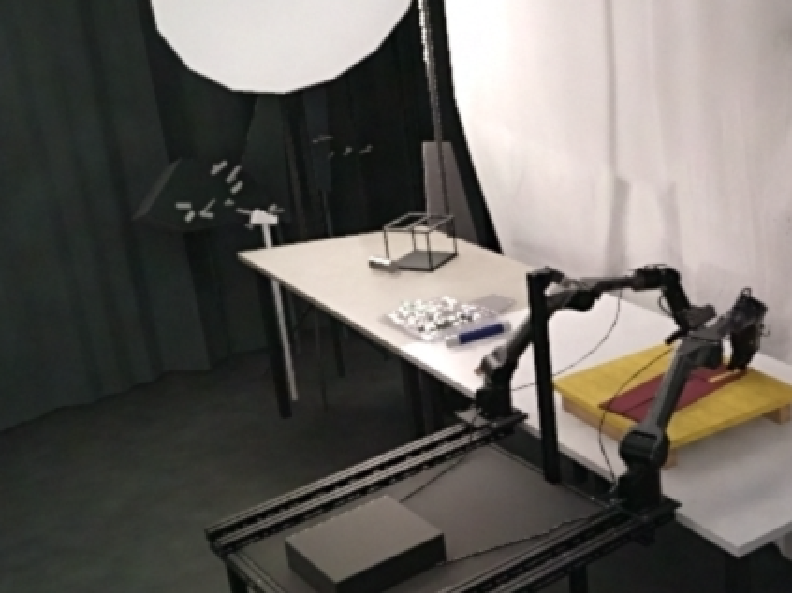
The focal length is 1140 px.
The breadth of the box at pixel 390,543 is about 0.29m.
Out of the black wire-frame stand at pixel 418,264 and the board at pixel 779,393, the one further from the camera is the black wire-frame stand.
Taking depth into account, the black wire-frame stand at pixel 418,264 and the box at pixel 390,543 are 2.02m apart.
